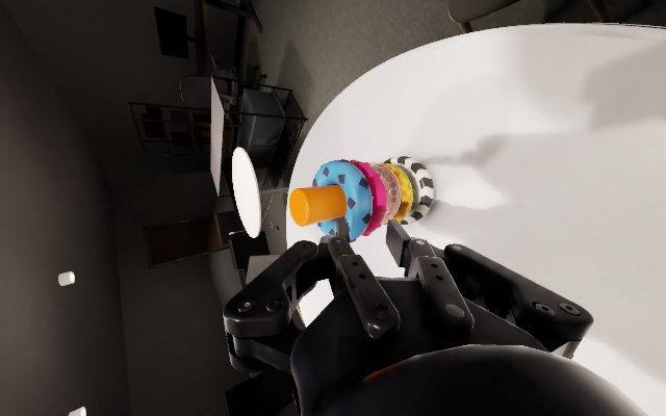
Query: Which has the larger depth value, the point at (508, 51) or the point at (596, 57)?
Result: point at (508, 51)
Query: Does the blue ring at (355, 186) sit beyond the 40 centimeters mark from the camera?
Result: no
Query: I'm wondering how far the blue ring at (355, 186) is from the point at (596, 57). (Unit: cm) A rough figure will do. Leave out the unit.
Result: 22
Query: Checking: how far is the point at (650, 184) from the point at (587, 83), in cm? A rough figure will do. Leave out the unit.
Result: 9
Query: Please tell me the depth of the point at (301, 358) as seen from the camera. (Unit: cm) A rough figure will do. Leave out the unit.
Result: 6
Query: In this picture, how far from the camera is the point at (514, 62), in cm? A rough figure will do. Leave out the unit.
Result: 21
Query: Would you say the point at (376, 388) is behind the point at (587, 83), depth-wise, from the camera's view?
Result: no
